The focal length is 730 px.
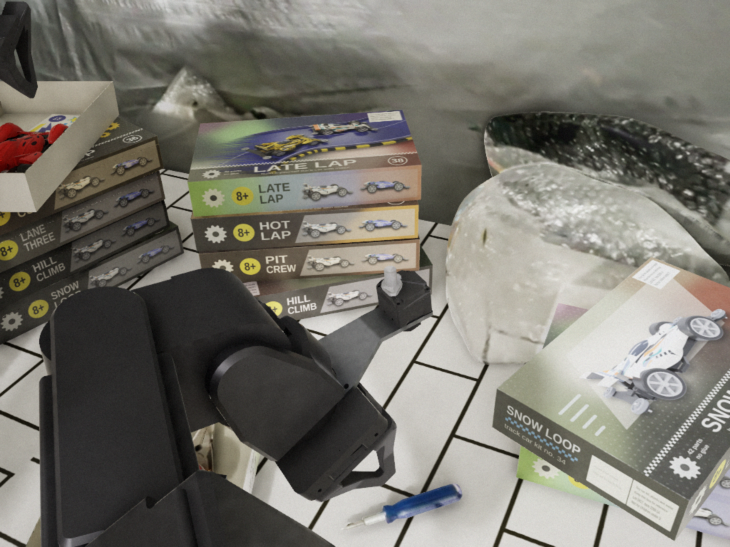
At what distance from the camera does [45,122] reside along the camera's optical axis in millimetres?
811

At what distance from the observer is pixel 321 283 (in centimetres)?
76.1

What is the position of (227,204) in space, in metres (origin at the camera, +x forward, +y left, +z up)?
(0.716, 0.135, 0.067)

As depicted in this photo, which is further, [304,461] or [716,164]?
[716,164]

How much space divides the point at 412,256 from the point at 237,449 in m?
0.266

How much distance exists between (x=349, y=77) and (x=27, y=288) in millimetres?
421

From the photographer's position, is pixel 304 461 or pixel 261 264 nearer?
pixel 304 461

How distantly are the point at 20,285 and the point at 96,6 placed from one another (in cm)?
42.7

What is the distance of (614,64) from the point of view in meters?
0.772

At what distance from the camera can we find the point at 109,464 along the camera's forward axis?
0.872 ft

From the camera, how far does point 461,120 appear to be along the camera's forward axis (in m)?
0.869

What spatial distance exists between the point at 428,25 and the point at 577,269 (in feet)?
0.979

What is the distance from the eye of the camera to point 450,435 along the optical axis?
641 millimetres

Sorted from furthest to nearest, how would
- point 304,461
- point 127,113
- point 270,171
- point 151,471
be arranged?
point 127,113 > point 270,171 > point 304,461 > point 151,471

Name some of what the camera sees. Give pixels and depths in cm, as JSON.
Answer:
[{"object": "blue handled screwdriver", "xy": [419, 507], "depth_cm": 56.7}]

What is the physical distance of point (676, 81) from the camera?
0.778 meters

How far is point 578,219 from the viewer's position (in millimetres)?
765

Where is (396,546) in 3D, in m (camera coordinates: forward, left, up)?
(0.553, -0.024, -0.206)
